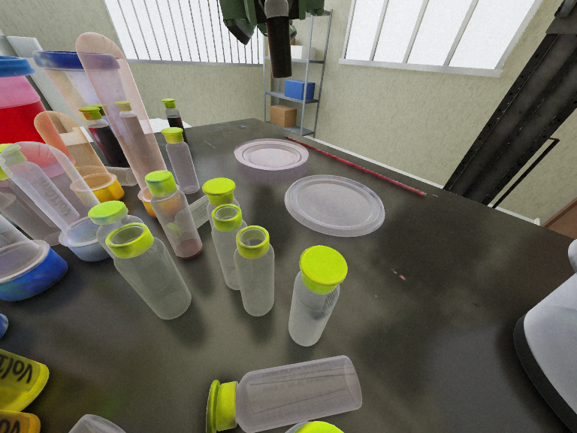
Query: Please report the distance between the lens and the test tube at (47, 168).
Result: about 9.5 cm
Query: Please identify which of pixel (484, 345) and the translucent lid at (306, 199) is nearest the camera.
Result: pixel (484, 345)
Query: How far is the open vial at (158, 271) from where the picture was taken?
Result: about 8.2 cm
Query: So how far away from us is the empty vial at (339, 389) in this picture?
Result: about 7.3 cm
